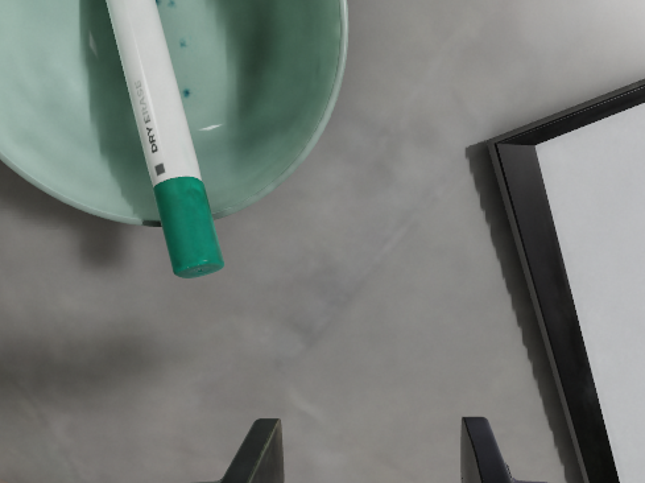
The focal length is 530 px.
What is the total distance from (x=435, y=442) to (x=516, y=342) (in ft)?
0.29

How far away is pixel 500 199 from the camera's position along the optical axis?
29.4 cm

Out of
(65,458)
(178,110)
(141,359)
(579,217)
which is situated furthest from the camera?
(65,458)

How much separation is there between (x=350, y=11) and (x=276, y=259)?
0.13 m

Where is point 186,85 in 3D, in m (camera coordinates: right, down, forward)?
(-0.063, -0.073, 0.279)

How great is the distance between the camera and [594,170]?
27.4 cm

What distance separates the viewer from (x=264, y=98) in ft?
0.90

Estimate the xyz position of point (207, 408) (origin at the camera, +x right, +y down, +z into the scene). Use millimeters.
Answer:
(-70, 107, 338)

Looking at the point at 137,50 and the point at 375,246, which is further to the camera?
the point at 375,246

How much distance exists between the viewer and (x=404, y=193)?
29.6 centimetres

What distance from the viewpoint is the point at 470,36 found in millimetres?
273

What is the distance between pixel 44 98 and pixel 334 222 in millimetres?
143

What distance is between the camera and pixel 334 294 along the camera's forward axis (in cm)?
31.4

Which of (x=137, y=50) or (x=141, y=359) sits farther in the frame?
(x=141, y=359)

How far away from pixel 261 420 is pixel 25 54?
0.20 m

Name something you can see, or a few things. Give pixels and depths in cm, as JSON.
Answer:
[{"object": "white marker", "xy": [180, 157], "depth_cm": 21.5}]

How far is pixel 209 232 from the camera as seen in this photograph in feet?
0.68

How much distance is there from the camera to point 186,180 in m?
0.21
